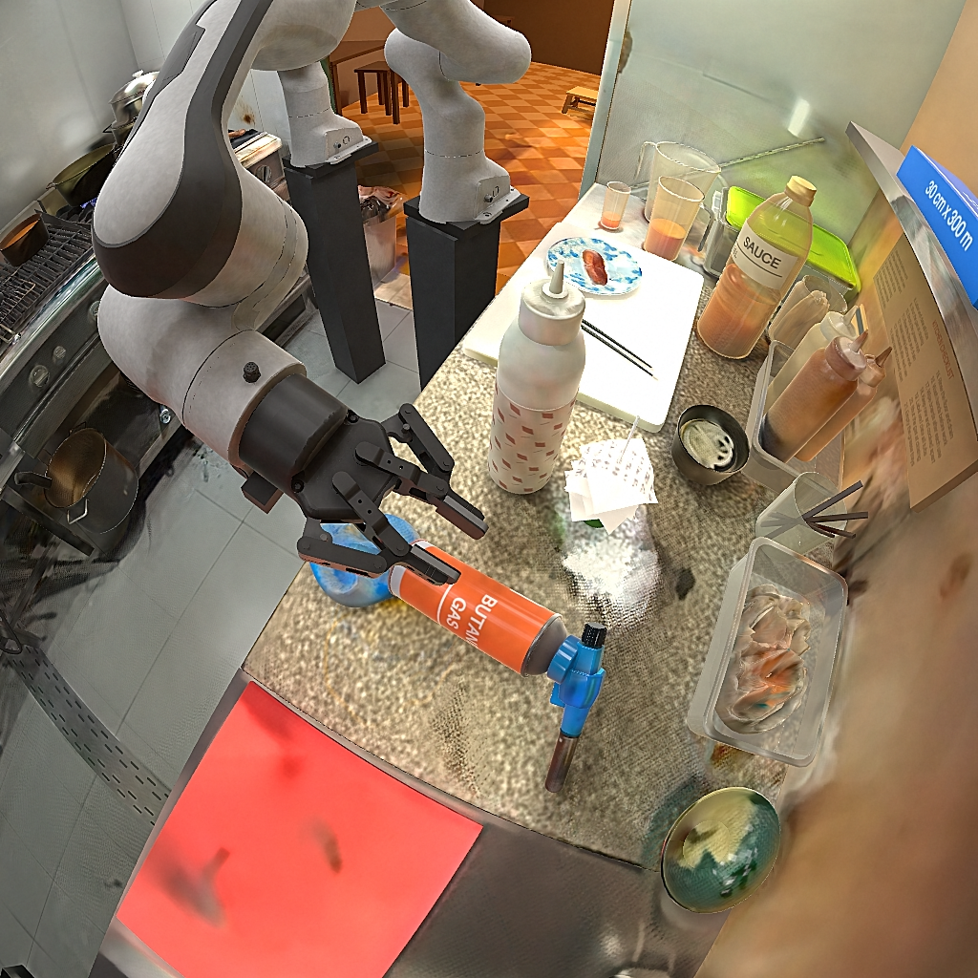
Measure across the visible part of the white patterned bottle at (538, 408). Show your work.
True size ≈ 7.4 cm
Edge pixels: (493, 399), (570, 415)
Size in pixels = sqrt((570 - 493)^2 + (415 - 399)^2) = 79 px
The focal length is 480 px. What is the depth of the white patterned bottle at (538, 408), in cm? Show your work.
Distance = focal length * true size / size in pixels = 480 * 7.4 / 79 = 45.0 cm
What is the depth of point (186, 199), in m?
0.174
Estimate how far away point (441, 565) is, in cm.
31.3
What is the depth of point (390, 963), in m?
0.304
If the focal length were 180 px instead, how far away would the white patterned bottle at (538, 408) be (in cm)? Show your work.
Distance = focal length * true size / size in pixels = 180 * 7.4 / 79 = 16.9 cm
